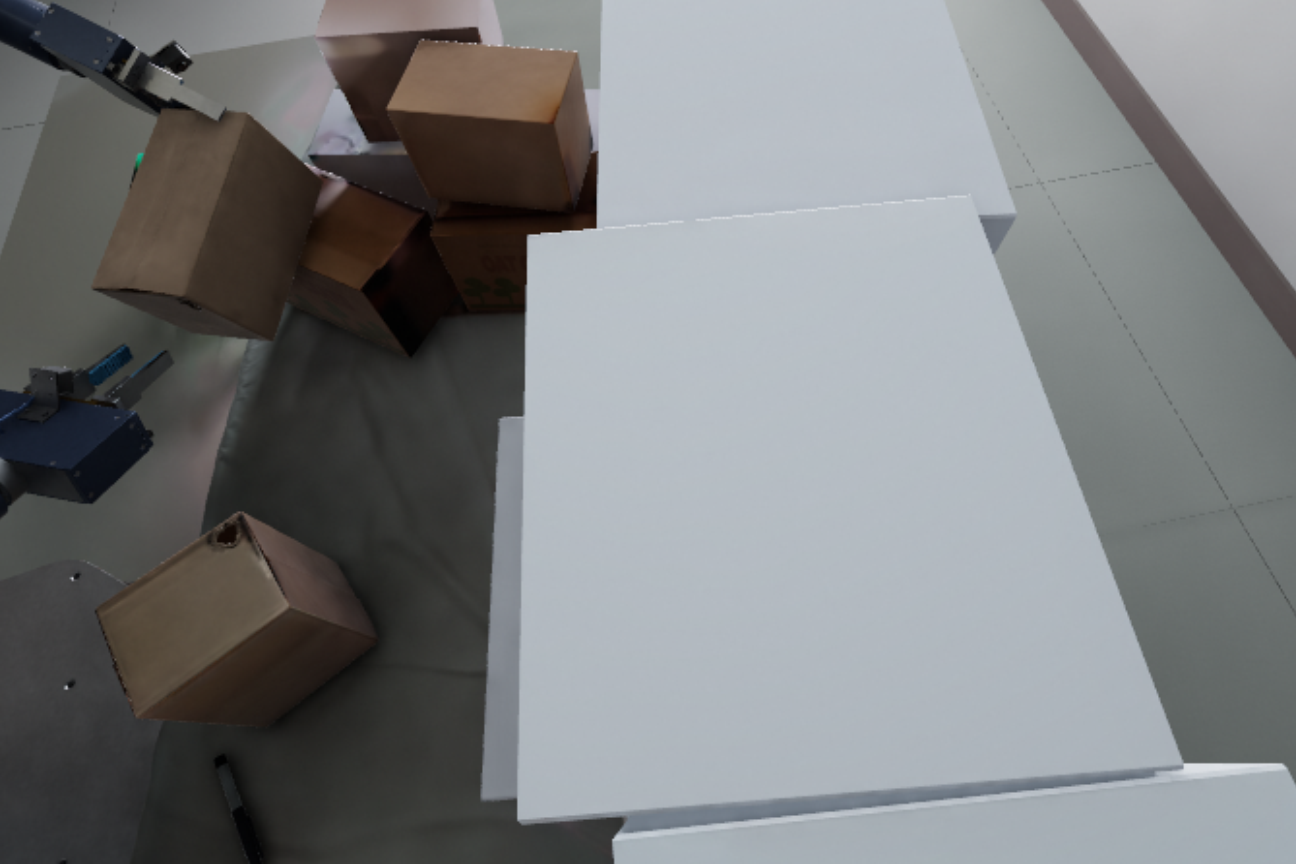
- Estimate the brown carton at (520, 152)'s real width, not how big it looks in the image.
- Best guess: 22.9 centimeters.
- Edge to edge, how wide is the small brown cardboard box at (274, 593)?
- I'd say 23.9 centimeters.
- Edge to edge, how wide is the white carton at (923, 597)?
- I'd estimate 30.0 centimeters.
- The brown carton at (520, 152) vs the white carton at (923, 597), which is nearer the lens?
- The closer one is the white carton.
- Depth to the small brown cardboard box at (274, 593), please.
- Roughly 64.3 centimeters.
